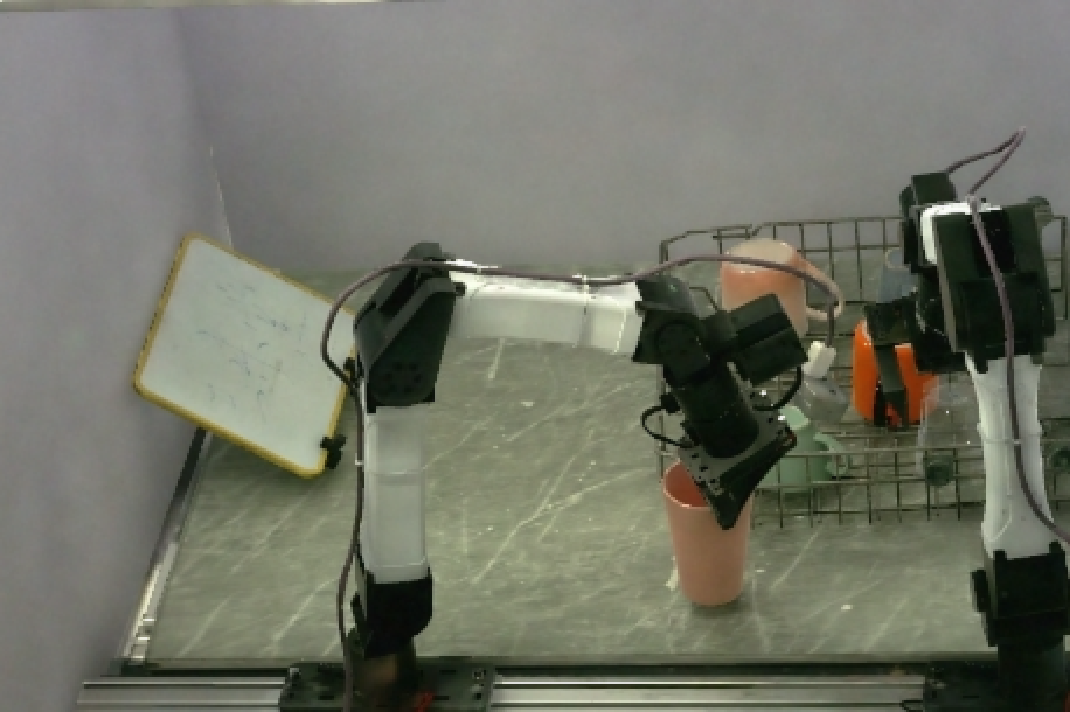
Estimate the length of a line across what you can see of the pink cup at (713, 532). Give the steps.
True span: about 7.3 cm
Edge pixels: (670, 532), (747, 532)
Apparent span = 747 - 670 = 77 px
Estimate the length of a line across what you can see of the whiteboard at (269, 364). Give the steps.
True span: about 21.5 cm
Edge pixels: (157, 308), (342, 401)
Apparent span = sqrt((342 - 157)^2 + (401 - 308)^2) = 207 px
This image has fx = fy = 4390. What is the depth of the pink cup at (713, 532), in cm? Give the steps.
Distance from the camera = focal length * true span / apparent span = 4390 * 7.3 / 77 = 416.2 cm
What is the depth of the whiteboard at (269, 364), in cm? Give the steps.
Distance from the camera = focal length * true span / apparent span = 4390 * 21.5 / 207 = 456.0 cm
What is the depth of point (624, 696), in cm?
414.0
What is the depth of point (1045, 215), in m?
4.63
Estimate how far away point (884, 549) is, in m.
4.30
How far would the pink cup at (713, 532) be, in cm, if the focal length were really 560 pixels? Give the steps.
Distance from the camera = focal length * true span / apparent span = 560 * 7.3 / 77 = 53.1 cm
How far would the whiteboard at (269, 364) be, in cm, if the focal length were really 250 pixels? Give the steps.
Distance from the camera = focal length * true span / apparent span = 250 * 21.5 / 207 = 26.0 cm
